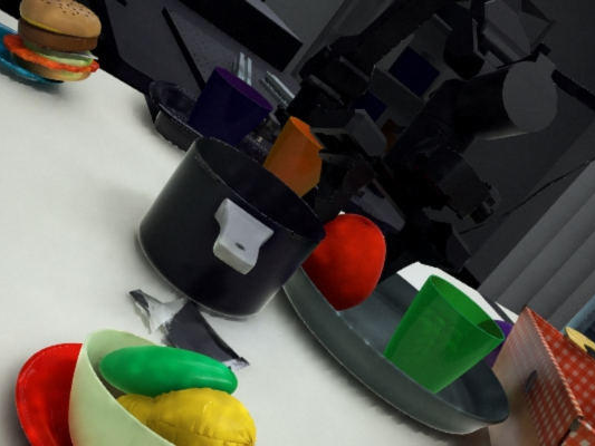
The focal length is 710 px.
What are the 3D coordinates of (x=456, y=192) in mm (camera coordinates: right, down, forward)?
(127, -25, 562)

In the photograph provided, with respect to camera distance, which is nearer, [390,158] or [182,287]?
[182,287]

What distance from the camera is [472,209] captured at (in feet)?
1.88

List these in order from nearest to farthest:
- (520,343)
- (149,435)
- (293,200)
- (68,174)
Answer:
(149,435) → (68,174) → (293,200) → (520,343)

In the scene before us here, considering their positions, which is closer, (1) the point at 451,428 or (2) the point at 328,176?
(1) the point at 451,428

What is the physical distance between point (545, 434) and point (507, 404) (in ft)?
0.36

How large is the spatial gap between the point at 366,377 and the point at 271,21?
1307 millimetres

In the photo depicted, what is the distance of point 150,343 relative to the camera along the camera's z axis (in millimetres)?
323

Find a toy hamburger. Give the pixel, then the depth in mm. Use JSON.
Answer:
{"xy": [59, 40], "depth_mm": 593}

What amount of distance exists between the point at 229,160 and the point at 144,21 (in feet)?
2.23

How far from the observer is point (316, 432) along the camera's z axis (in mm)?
437

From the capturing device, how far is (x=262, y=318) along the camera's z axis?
526 millimetres

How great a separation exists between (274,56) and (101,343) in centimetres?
150.1

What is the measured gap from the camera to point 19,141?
0.50m

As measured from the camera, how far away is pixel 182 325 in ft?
1.42

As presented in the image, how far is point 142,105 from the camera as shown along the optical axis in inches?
30.97

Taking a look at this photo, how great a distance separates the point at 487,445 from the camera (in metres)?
0.61

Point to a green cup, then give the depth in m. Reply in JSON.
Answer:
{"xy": [437, 330], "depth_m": 0.546}

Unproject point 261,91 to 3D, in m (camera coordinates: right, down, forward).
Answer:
(-0.063, -0.231, 1.240)

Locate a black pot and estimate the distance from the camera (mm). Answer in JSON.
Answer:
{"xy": [246, 240], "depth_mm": 403}
